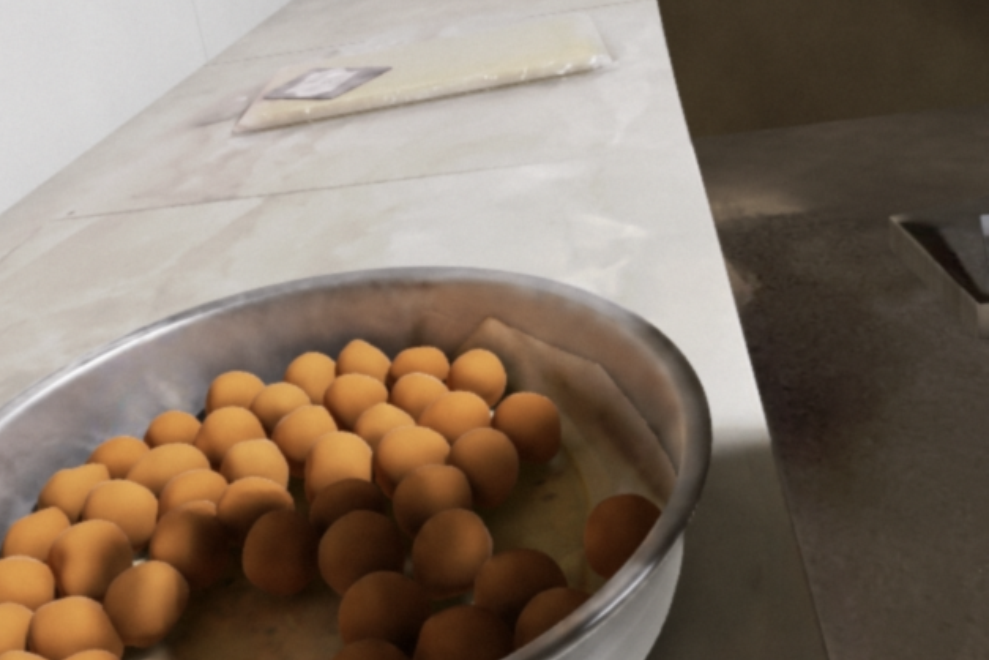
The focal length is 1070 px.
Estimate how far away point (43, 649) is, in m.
0.33
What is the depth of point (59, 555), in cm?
37.0
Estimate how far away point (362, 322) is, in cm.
48.3
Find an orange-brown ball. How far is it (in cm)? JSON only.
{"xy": [183, 547], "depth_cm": 36.1}
